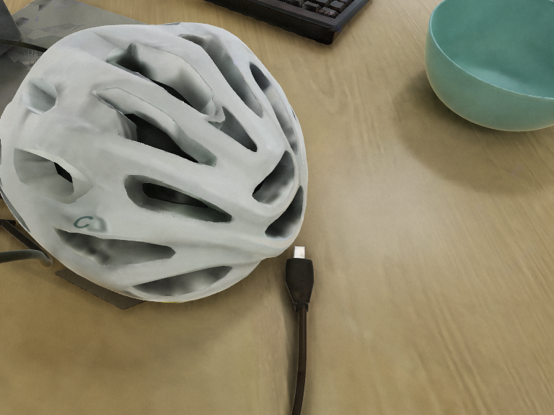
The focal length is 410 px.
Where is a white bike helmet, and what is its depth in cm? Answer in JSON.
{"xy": [90, 171], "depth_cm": 22.0}
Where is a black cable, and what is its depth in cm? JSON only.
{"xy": [299, 264], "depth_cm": 30.3}
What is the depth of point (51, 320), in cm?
28.8
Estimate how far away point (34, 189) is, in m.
0.238
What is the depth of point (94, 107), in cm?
22.9
